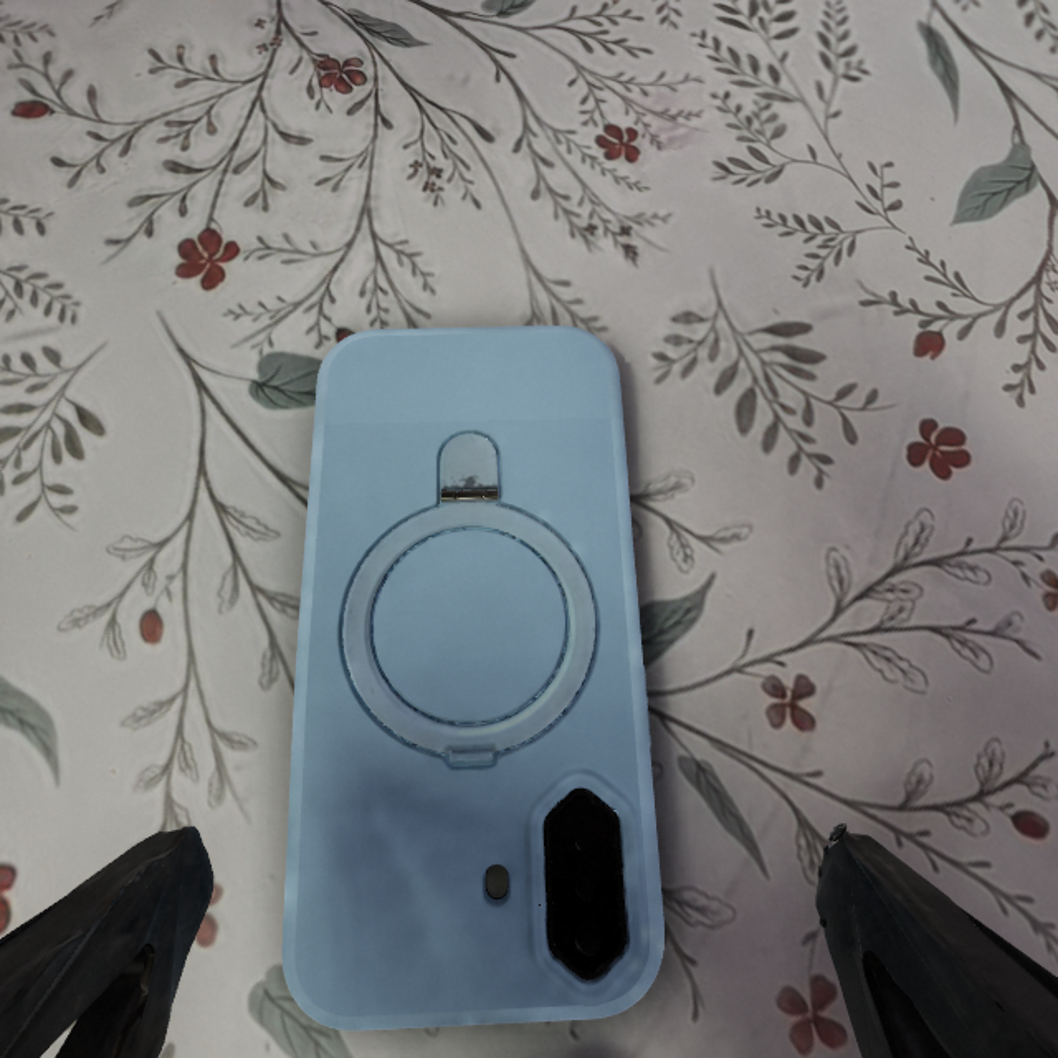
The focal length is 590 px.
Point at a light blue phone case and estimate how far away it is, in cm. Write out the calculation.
Pixel: (506, 675)
Opposite edges: (454, 327), (475, 1024)
Apparent span = sqrt((475 - 454)**2 + (1024 - 327)**2) = 697 px
Actual span ~ 14.8 cm
Depth = focal length * actual span / apparent span = 590 * 14.8 / 697 = 12.5 cm
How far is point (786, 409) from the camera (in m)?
0.157
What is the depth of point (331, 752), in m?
0.120
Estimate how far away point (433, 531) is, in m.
0.133
